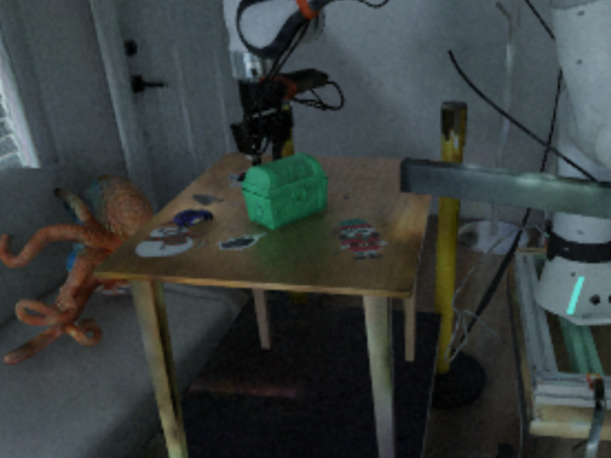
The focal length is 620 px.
Tell me whether pixel [69, 80] is closer to the camera than pixel [116, 264].

Nope

What's the camera-distance offset of pixel [21, 215] beyond the green treasure chest near [264, 193]?

0.86 m

Which is closer to where the photo was taken from, pixel [578, 155] or pixel [7, 375]?

Pixel [578, 155]

Could you figure out which of pixel [596, 266] and pixel [3, 419] is farther away?

Pixel [3, 419]

Pixel [7, 375] from the green treasure chest near [264, 193], distance?

0.99 m

